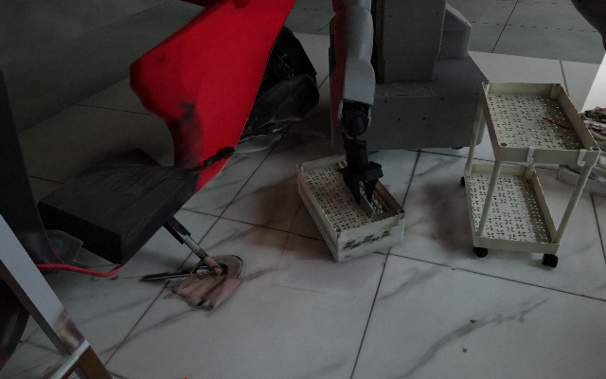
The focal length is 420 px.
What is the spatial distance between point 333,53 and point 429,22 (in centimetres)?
36.4

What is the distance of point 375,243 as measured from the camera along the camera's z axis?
3.607 feet

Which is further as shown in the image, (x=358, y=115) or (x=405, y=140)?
(x=405, y=140)

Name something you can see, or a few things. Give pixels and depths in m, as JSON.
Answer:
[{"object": "pink rag", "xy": [219, 291], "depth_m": 1.021}, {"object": "white bottom tray", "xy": [529, 178], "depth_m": 1.250}, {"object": "white perforated tray", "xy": [564, 154], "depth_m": 0.860}, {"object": "stacked tray", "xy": [401, 216], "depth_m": 1.073}]

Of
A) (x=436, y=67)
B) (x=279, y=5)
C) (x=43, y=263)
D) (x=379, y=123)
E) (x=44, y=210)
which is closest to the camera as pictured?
(x=43, y=263)

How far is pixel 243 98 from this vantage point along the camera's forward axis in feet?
3.920

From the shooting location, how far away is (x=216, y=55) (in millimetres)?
1086

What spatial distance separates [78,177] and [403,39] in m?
1.001

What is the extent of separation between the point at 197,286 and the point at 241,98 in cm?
52.2

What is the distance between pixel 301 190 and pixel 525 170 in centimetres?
66.7

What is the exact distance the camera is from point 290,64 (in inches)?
58.87

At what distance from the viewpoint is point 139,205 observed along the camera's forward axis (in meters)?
1.017

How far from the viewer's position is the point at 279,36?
1434 mm

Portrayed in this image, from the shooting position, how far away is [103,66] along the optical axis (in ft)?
7.690

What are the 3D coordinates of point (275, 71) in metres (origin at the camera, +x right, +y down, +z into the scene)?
(-0.091, -0.383, 1.380)

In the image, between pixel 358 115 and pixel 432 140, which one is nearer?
pixel 358 115

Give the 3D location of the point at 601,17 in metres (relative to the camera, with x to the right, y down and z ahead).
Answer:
(0.732, -0.421, 1.040)

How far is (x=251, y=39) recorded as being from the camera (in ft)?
3.728
